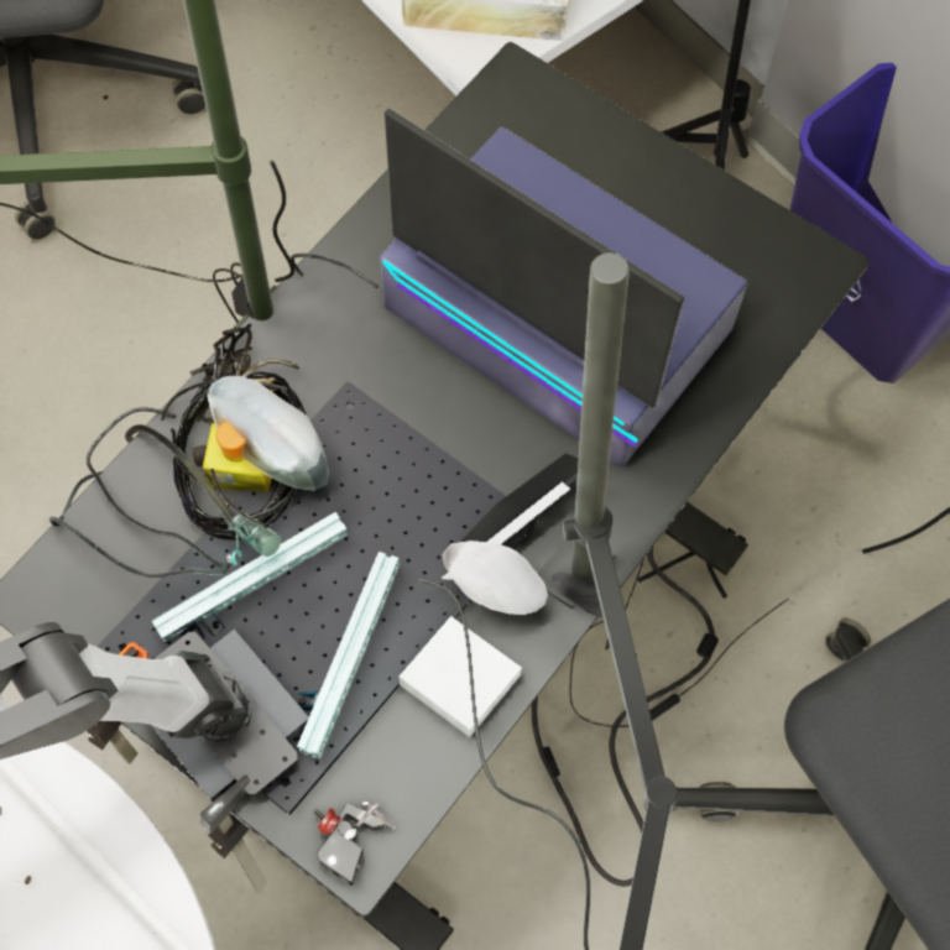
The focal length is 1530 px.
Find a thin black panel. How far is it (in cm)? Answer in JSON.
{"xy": [513, 254], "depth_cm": 171.7}
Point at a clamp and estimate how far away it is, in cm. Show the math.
Position in the image: (335, 845)
Opposite edges: (320, 864), (368, 801)
Size in the image = sqrt((368 - 320)^2 + (864 - 801)^2) = 79 px
Actual size: about 8.6 cm
Depth = focal length * actual size / size in the image = 1530 * 8.6 / 79 = 166.6 cm
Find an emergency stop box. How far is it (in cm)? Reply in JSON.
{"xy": [226, 448], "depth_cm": 178.6}
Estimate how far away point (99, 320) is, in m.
2.90
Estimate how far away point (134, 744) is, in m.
2.57
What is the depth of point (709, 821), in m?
2.52
